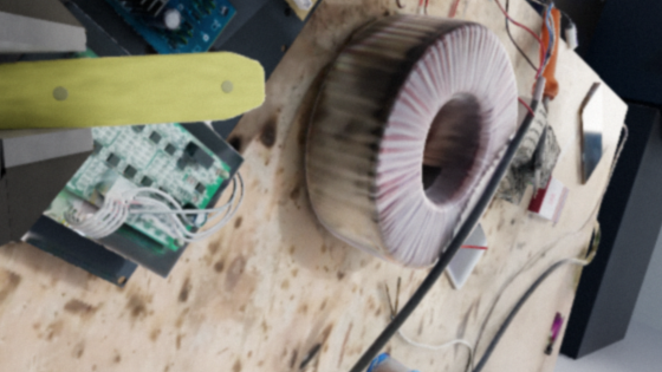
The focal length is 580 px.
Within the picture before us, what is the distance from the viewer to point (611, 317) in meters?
1.75

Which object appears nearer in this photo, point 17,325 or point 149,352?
point 17,325

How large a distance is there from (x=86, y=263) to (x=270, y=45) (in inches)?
6.56

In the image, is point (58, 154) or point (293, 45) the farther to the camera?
point (293, 45)

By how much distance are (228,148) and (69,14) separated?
0.17 m

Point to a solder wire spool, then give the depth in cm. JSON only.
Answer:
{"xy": [385, 371], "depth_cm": 60.5}

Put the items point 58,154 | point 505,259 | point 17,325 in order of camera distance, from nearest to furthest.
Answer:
point 58,154, point 17,325, point 505,259

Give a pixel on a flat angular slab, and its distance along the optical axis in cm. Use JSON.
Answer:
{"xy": [589, 156], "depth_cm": 94.8}

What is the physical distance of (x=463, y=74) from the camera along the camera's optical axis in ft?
1.44

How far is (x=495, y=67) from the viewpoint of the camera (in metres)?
0.47

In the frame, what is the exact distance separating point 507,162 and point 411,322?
0.24 meters

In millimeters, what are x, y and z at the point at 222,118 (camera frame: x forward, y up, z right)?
(181, 21, -34)

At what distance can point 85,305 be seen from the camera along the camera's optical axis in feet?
1.15

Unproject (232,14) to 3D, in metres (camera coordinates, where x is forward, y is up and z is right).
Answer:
(0.330, 0.099, -0.057)

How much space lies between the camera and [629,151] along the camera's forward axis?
1.52m

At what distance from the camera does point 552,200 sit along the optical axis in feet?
2.77

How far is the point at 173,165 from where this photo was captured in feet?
0.91

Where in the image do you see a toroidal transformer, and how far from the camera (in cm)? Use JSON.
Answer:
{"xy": [433, 83], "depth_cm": 41.2}

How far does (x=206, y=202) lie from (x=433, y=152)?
28.5cm

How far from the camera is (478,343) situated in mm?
793
